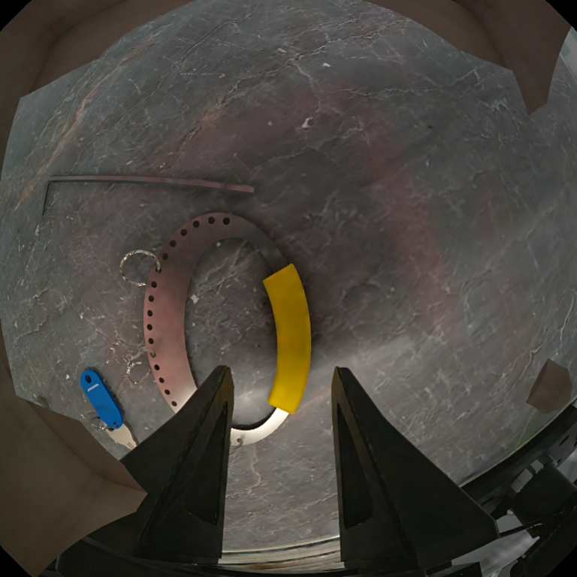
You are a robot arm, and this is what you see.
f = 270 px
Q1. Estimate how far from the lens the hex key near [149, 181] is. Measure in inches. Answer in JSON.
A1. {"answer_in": 4.9}

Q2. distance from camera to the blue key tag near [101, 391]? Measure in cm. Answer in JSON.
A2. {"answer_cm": 14.1}

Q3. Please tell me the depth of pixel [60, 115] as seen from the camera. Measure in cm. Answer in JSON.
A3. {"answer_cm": 12.1}

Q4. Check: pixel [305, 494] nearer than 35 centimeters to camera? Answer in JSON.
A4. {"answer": true}

